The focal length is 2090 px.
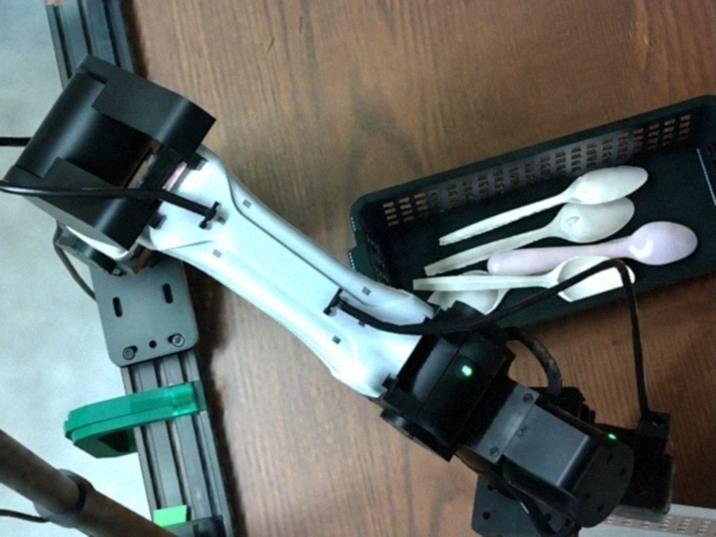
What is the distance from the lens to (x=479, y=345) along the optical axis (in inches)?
49.17

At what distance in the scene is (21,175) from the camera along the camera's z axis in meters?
1.209

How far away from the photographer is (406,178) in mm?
1640

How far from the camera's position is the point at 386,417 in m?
1.257

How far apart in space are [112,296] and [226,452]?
148mm

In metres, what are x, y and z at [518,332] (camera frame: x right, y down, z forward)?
(0.100, 0.040, 1.301)

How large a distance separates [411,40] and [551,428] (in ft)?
1.620

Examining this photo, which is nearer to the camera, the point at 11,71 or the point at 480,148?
the point at 480,148

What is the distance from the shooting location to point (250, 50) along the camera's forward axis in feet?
5.486

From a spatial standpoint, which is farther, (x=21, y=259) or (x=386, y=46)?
(x=21, y=259)

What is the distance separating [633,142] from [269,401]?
34.1 cm

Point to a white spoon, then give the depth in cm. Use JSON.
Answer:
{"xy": [593, 185], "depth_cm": 160.1}

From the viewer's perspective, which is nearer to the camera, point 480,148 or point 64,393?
point 480,148

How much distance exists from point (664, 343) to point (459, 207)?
188 millimetres

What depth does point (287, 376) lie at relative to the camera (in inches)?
63.56

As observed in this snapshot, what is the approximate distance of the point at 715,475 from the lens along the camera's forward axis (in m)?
1.573

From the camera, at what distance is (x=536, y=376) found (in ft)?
5.247

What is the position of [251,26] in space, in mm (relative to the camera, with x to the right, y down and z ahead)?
(-86, -194, 1676)
